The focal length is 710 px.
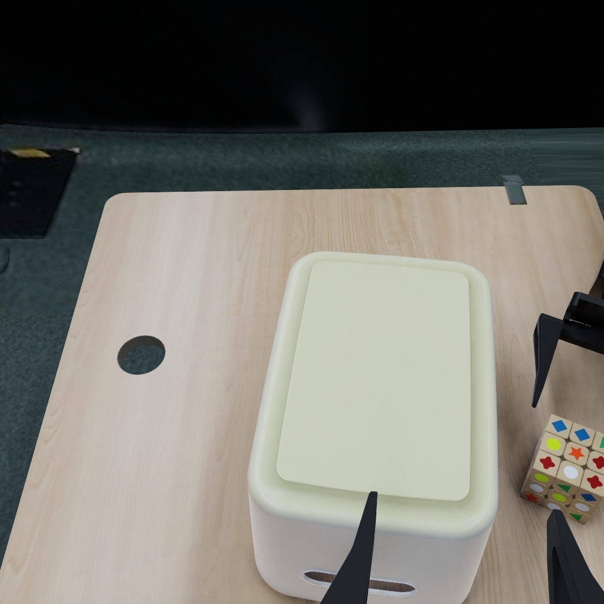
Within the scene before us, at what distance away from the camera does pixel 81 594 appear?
581 mm

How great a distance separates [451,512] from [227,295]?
0.39 m

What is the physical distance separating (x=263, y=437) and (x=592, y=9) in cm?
156.6

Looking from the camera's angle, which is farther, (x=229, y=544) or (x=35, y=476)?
(x=35, y=476)

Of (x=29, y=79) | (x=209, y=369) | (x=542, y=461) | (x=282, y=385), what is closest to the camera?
(x=282, y=385)

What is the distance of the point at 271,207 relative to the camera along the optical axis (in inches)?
34.13

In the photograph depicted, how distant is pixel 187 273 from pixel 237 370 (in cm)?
14.7

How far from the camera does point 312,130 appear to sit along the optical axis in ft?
6.37

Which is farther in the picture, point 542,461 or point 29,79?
point 29,79

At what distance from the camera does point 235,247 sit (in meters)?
0.83

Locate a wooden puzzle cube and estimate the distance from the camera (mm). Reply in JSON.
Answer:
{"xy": [564, 475], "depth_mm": 570}

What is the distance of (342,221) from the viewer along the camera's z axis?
84.6 centimetres

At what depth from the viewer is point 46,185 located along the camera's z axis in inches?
75.51

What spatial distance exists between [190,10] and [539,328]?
1.38 meters

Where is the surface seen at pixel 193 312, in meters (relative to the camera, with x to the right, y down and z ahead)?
(-0.117, 0.011, 0.766)

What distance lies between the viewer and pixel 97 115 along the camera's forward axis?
6.418 ft

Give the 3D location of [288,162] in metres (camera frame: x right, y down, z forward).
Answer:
(-0.036, -0.383, 1.952)

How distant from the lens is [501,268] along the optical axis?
78.9 cm
